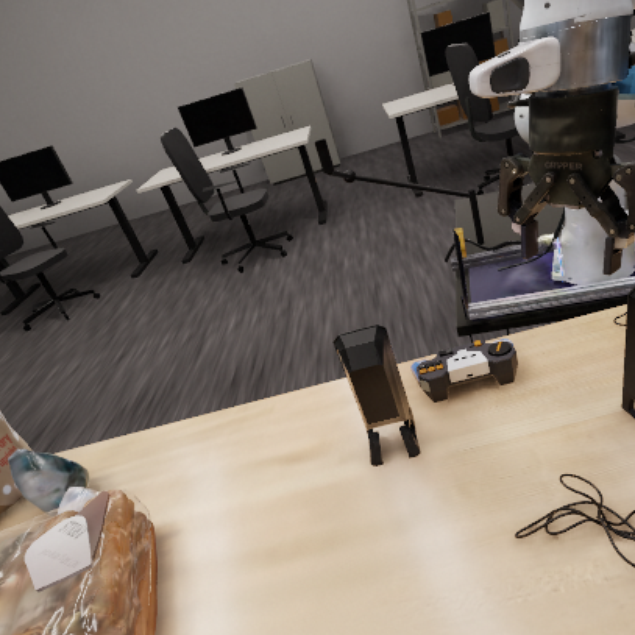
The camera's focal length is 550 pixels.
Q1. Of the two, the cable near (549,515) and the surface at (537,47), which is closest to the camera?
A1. surface at (537,47)

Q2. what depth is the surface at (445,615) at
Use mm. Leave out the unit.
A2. 472

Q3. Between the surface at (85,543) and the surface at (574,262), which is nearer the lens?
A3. surface at (85,543)

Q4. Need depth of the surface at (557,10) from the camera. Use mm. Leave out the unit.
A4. 416

